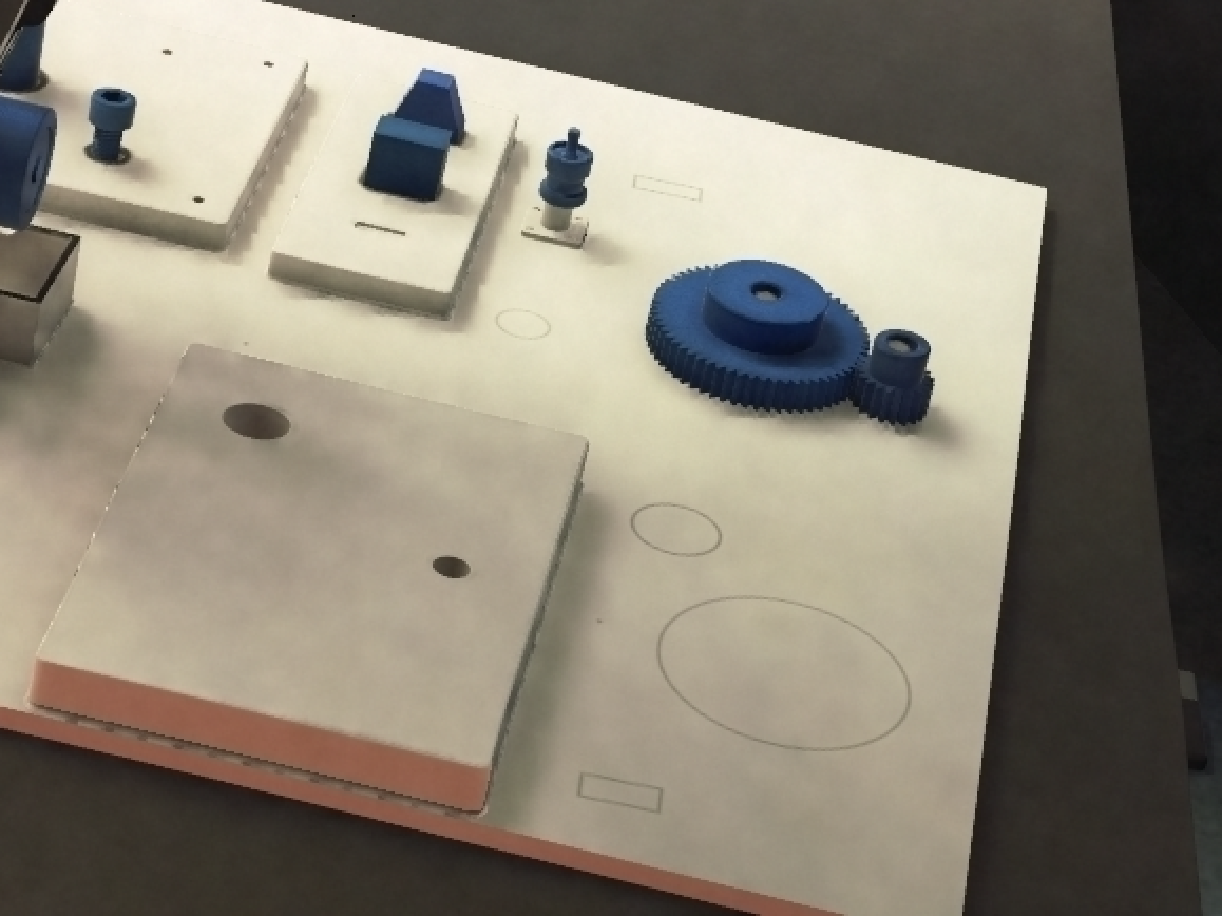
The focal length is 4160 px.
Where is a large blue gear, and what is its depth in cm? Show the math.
Position in the image: (710, 311)
Edges: (650, 305), (861, 362)
Size in pixels = √((861 - 650)² + (362 - 305)²) = 219 px
Actual size ≈ 6.0 cm
Depth = focal length × actual size / size in pixels = 4160 × 6.0 / 219 = 114.0 cm
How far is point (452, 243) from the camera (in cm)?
115.7
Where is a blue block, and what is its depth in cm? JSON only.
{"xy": [399, 163], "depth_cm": 117.2}
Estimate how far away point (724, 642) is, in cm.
102.3
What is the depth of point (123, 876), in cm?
90.8
